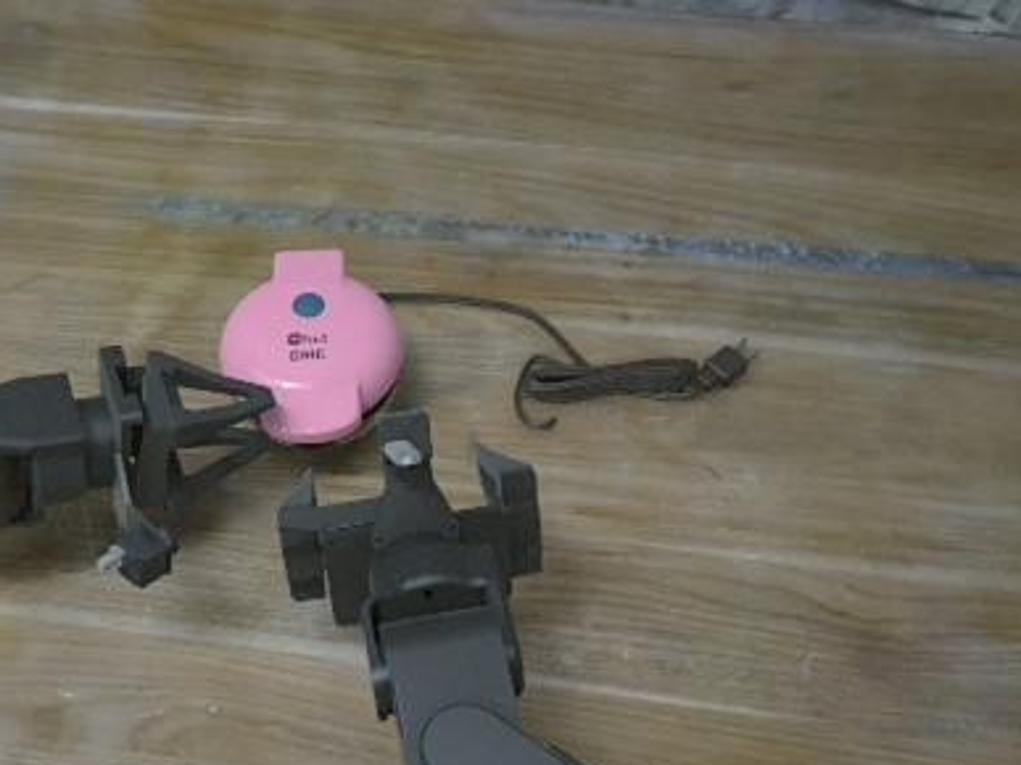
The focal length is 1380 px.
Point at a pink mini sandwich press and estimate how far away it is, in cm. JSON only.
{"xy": [304, 323], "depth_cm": 90.1}
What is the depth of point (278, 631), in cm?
86.7
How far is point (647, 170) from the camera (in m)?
1.065
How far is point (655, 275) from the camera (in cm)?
100.9
